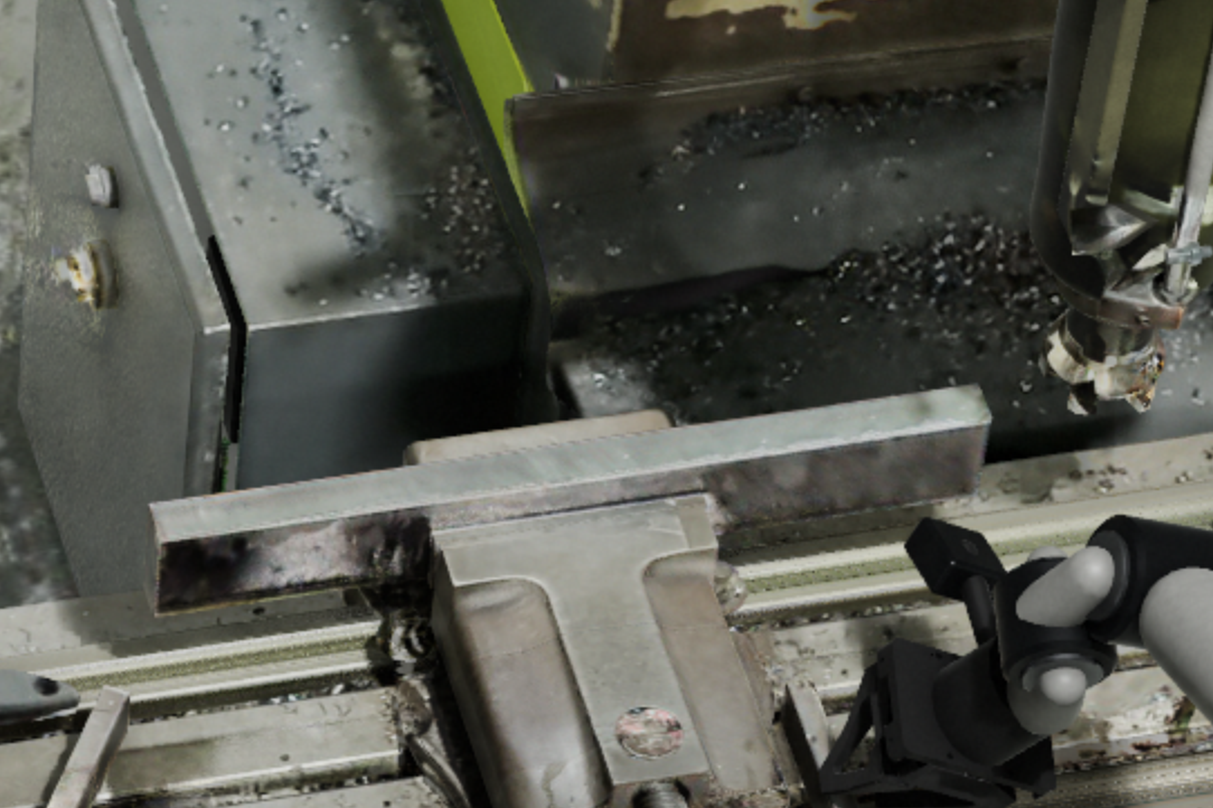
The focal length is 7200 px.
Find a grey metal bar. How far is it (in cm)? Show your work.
Pixel: (860, 446)
Edges: (143, 561), (989, 437)
Span in the image = √((989 - 143)² + (561 - 437)²) = 855 px
Physical span ≈ 45.9 cm
Depth = focal length × physical span / span in the image = 7200 × 45.9 / 855 = 386.5 cm
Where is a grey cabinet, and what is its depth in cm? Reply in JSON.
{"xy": [137, 312], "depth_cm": 443.9}
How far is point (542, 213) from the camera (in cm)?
411.4
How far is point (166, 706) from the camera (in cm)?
381.7
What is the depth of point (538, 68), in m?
4.25
